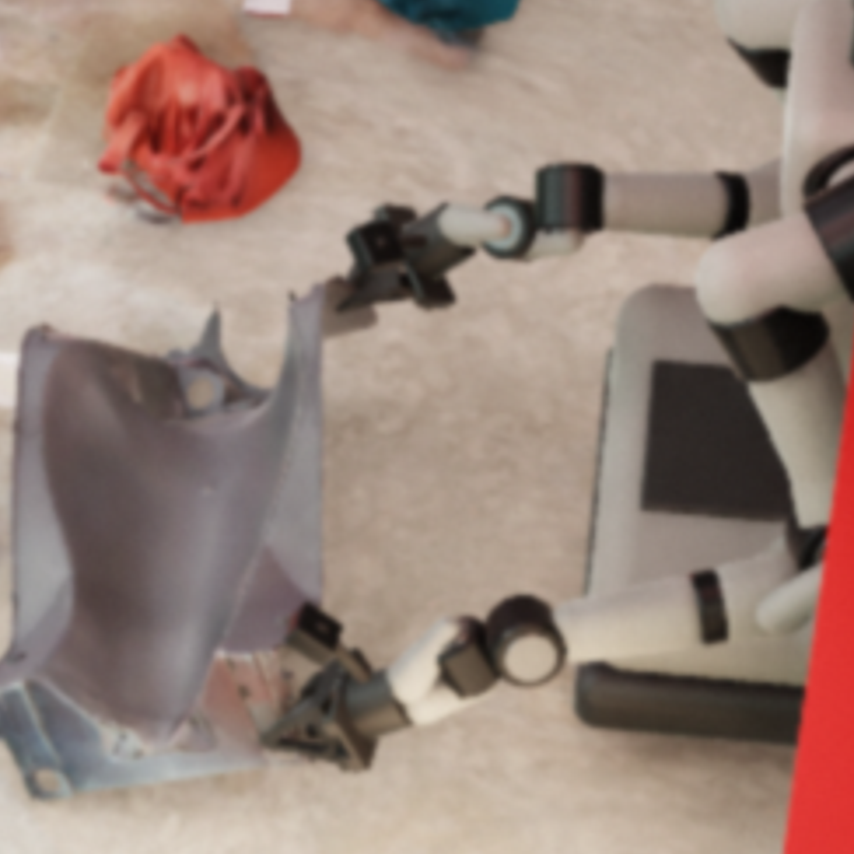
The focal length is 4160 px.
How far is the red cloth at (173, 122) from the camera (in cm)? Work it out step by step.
Real span ≈ 21.3 cm
Edges: (110, 91), (289, 180)
Span in pixels = √((289 − 110)² + (180 − 91)²) = 200 px
Depth = focal length × real span ÷ span in pixels = 4160 × 21.3 ÷ 200 = 443.0 cm
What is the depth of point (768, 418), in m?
3.49
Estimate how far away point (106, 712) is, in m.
3.71
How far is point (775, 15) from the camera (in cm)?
364.9
